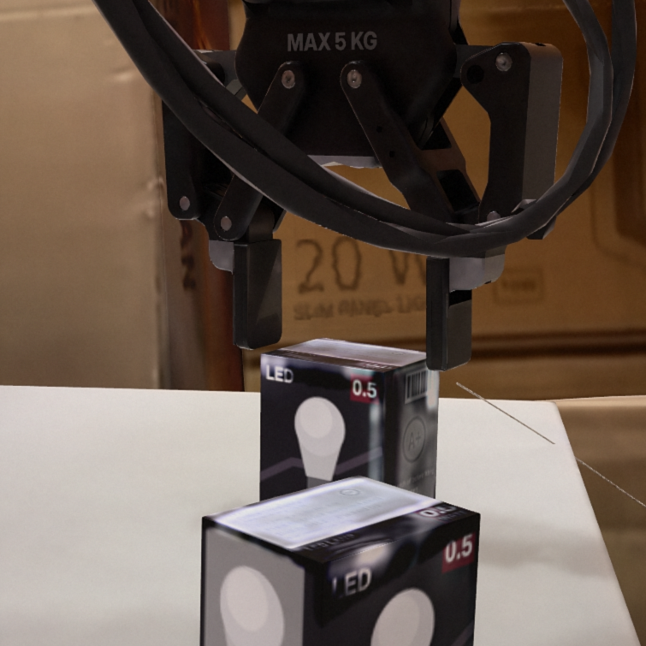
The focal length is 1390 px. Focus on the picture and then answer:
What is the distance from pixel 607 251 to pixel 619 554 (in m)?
0.188

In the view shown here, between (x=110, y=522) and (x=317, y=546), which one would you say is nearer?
(x=317, y=546)

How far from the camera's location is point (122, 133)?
85.6 cm

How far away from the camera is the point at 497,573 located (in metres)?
0.440

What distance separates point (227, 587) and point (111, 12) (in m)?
0.133

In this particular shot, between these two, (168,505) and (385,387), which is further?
(168,505)

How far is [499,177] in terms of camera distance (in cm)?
42.2

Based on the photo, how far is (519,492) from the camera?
1.724 feet

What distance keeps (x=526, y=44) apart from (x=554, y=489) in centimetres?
18.8

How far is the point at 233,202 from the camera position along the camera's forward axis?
0.477 metres

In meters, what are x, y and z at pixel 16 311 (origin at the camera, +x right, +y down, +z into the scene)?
(-0.194, -0.007, 0.880)

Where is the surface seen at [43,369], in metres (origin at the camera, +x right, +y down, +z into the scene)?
(-0.178, 0.029, 0.879)

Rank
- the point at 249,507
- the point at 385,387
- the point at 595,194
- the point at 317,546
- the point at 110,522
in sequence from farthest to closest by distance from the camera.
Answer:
the point at 595,194
the point at 110,522
the point at 385,387
the point at 249,507
the point at 317,546

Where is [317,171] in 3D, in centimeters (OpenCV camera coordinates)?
(-0.1, -2.7, 24.4)

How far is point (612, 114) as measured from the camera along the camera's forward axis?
321 mm

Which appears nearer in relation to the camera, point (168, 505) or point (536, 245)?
point (168, 505)

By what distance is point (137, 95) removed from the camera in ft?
2.794

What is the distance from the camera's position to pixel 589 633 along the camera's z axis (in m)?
0.395

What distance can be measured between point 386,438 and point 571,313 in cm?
42.0

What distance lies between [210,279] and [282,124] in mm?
510

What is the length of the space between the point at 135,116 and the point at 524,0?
248 millimetres

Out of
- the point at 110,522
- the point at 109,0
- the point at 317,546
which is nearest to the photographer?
the point at 109,0

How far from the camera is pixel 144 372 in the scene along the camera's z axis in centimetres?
86.6
